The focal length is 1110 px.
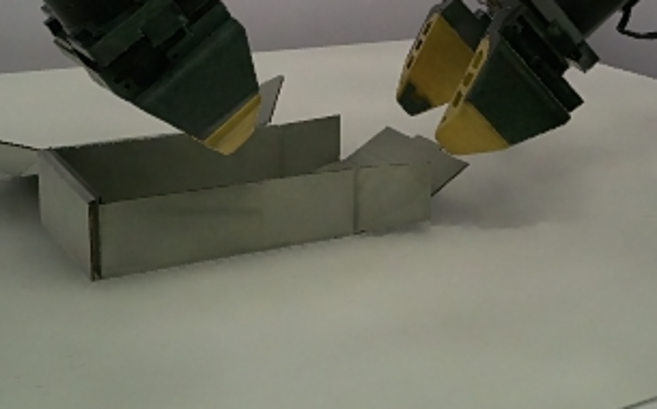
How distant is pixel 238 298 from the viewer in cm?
54.1

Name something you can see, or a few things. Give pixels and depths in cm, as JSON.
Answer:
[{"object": "grey cardboard box", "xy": [134, 192], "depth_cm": 65.8}]

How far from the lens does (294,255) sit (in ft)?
1.950

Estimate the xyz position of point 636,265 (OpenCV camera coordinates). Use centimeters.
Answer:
(16.3, 3.3, 58.4)

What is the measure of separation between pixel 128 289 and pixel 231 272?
0.053 metres

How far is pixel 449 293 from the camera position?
54.8cm

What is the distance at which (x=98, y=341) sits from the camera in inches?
19.58

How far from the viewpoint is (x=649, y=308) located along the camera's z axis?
1.748ft

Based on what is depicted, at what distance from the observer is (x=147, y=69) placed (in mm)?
505

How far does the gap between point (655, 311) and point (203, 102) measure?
0.236 metres

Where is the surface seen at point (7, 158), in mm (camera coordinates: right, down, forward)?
(-187, -28, 664)

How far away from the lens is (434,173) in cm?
65.6

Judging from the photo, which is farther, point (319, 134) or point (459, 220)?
point (319, 134)

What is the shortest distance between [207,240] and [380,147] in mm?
169

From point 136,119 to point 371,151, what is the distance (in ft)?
0.741

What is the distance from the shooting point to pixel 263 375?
0.468 meters
